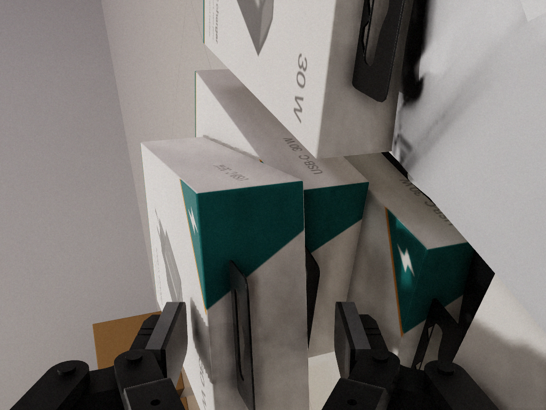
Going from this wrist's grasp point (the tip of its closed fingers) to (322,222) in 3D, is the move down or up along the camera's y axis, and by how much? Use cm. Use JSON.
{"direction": "up", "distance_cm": 4.0}

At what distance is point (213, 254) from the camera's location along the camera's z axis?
0.173 meters

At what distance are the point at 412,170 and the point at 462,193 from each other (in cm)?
2.4

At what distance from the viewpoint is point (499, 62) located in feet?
0.374

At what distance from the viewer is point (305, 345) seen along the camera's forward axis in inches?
7.63

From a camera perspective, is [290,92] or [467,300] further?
[467,300]

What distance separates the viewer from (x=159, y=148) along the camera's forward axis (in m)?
0.270

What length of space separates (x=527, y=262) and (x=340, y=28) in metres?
0.079

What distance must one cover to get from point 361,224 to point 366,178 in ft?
0.064

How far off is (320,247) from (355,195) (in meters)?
0.027

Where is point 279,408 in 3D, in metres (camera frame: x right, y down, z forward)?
(0.002, 0.076, 0.196)

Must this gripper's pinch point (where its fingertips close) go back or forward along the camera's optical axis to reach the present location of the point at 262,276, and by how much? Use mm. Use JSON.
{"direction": "back", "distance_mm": 21}

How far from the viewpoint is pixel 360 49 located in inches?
5.93

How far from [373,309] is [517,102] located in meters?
0.128

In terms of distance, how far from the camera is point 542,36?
103 mm

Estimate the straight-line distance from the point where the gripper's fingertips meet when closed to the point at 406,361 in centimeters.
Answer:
6.2

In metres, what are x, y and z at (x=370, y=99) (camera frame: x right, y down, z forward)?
(0.030, -0.033, 0.163)

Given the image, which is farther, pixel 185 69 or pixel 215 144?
pixel 185 69

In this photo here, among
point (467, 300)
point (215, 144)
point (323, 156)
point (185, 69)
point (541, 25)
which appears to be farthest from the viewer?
point (185, 69)

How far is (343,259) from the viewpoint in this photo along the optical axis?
22.9 centimetres

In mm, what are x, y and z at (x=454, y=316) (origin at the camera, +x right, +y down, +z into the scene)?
(72, 44, 208)

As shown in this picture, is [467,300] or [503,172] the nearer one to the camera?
[503,172]

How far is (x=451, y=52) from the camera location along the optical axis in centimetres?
12.7

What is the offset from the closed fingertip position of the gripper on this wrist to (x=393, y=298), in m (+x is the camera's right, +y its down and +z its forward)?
(0.052, -0.010, 0.002)

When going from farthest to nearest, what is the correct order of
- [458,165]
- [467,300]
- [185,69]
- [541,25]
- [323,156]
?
[185,69]
[467,300]
[323,156]
[458,165]
[541,25]

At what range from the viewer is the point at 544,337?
0.137m

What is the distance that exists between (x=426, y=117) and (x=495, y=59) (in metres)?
0.031
